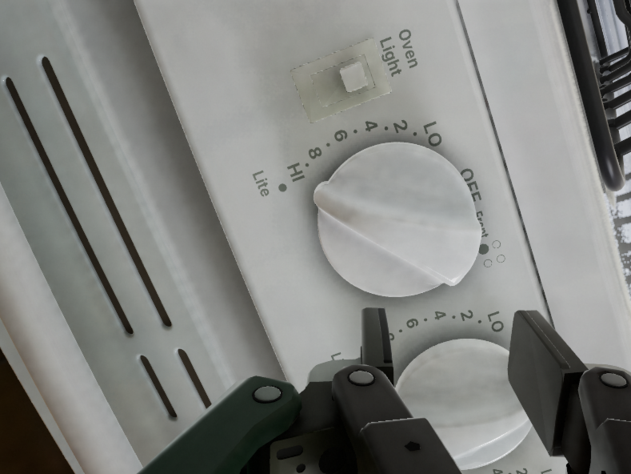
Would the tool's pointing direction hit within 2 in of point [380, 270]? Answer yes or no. yes
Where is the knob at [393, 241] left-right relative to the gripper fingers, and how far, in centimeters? 1.4 cm to the left
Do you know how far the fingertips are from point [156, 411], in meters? around 0.158 m
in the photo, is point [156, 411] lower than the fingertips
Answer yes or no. yes
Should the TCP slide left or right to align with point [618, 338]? right
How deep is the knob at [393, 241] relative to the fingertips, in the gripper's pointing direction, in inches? around 0.6 in
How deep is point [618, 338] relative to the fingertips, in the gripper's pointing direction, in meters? around 0.040 m
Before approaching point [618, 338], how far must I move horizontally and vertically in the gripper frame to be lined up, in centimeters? 6.9 cm to the right / 1.9 cm down
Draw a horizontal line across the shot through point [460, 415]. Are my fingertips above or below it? above
